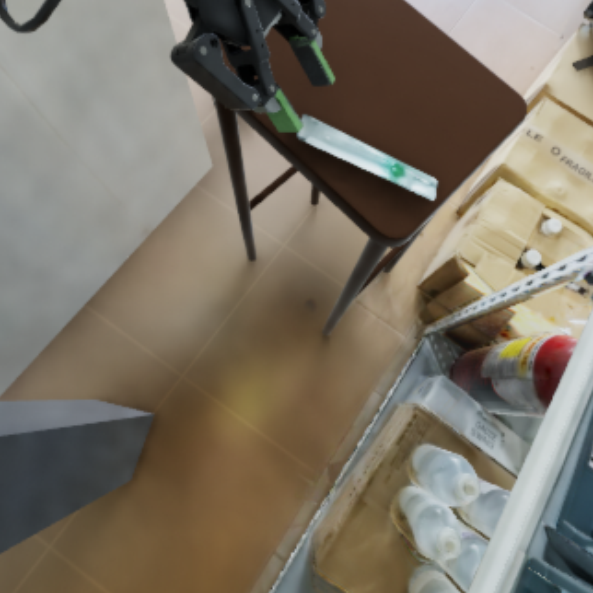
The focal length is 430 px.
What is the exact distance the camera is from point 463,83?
426mm

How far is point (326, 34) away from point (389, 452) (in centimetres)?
70.7

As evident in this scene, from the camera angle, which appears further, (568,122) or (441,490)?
(568,122)

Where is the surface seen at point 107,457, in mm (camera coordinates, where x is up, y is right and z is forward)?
(-270, -317, 819)

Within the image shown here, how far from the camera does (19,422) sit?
0.575 metres

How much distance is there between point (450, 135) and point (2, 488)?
0.604m

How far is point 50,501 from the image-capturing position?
0.649 meters

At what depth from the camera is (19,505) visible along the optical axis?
0.568m

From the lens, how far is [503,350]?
781 mm

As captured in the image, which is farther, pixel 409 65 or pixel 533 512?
pixel 409 65

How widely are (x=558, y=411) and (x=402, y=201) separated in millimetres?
226

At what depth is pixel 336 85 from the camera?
420 millimetres

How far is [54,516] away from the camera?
0.676 metres

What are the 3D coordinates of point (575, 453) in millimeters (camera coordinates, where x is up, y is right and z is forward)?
(-115, 210, 313)

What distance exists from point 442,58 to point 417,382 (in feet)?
2.440

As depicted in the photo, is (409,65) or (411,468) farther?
(411,468)

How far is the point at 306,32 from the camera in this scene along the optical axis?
0.314 m
